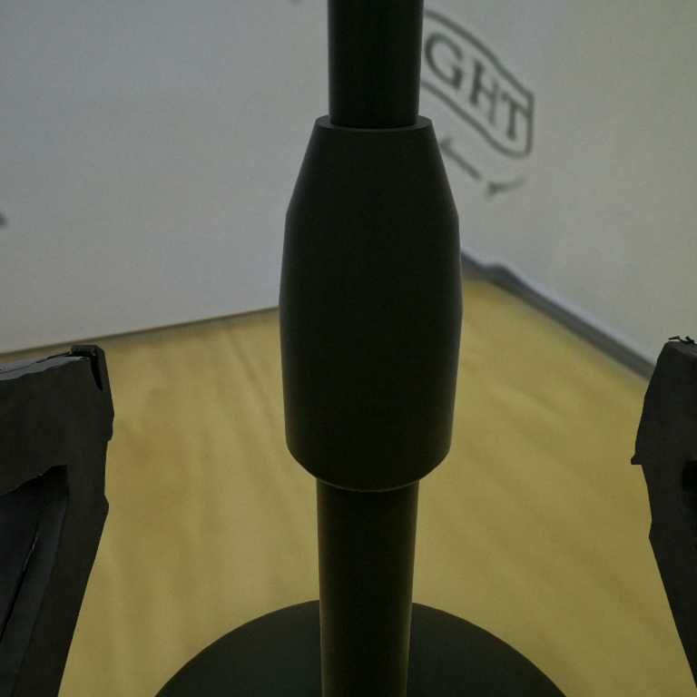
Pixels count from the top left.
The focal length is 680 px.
tool-frame move to the black microphone stand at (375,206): 0.0 cm to the right, 1.9 cm up and 0.9 cm forward
point (425,427) offset from fingertips: 0.7 cm to the right, 1.0 cm down and 0.8 cm forward
alignment offset from the gripper's centerline to point (309,464): 0.8 cm to the left and 1.6 cm down
